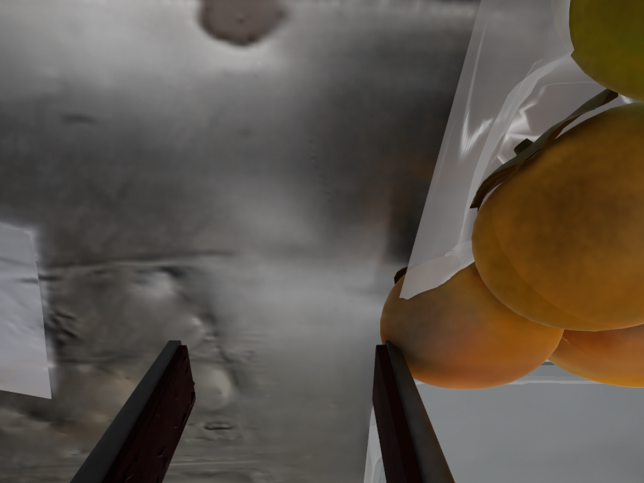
**Question:** Depth of the surface at (x=114, y=388) from the viewer?
**Answer:** 187 mm

**Question:** distance from camera to the surface at (x=150, y=481)?
**Answer:** 81 mm

**Question:** Tell me if the surface at (x=209, y=453) is nearer to the camera than 300 mm. True or false?
**Answer:** true

**Question:** So how far away from us is the surface at (x=196, y=466) in this picture?
**Answer:** 248 mm

**Question:** How far off is the surface at (x=530, y=345) from the surface at (x=179, y=149)?
**Answer:** 110 mm

**Question:** How far does the surface at (x=179, y=149) lie from the point of view of this shot?
**Answer:** 107 mm

**Question:** Where along the depth axis is the surface at (x=332, y=48), counting from the camera?
**Answer:** 91 mm

